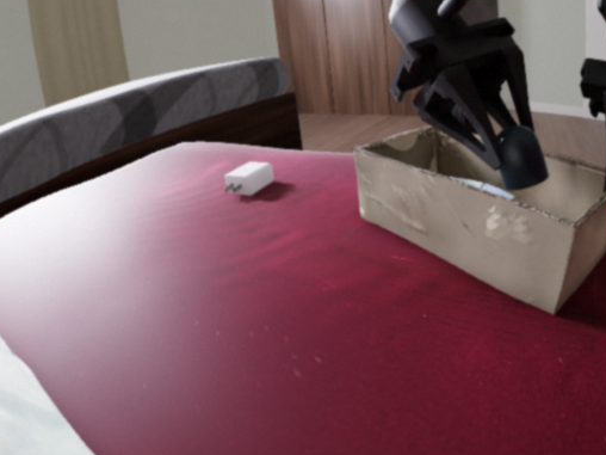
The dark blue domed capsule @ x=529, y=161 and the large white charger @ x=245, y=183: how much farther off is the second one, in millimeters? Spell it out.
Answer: Two hundred twenty-two millimetres.
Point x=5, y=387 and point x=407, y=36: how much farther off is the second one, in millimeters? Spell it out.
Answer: One hundred three millimetres.
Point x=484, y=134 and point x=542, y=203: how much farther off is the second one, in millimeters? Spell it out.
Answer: Fifty-nine millimetres.
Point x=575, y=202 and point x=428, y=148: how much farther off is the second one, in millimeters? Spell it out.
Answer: One hundred twenty-five millimetres.
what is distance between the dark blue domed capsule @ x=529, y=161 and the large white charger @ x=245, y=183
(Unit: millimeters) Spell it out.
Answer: Three hundred sixteen millimetres.
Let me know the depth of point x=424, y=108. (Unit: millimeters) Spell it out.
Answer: Two hundred seventy-two millimetres.
